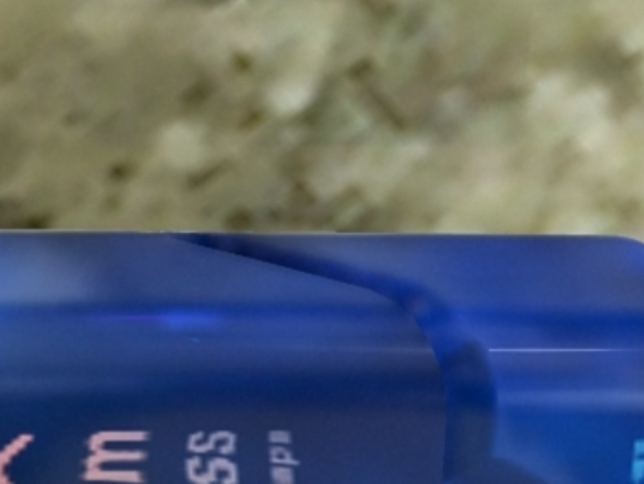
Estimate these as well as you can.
What's the camera's distance to the spot at 554,254, in inches?
Approx. 4.9 in.

i need the depth for the spot at 622,145
[inches]
Approx. 7.2 in.

Is it the spot at 307,300 or the spot at 286,193 that's farther from the camera?
The spot at 286,193.

What's the depth to the spot at 119,159, in inches?
Approx. 7.1 in.

Compute the depth of the spot at 59,174 in camera coordinates. [inches]
Approx. 7.1 in.

How far is the spot at 554,220 from me, looking through this camera, in inches?
Approx. 7.3 in.

distance from the spot at 59,174 to the spot at 622,145, in inches?
Approx. 2.1 in.

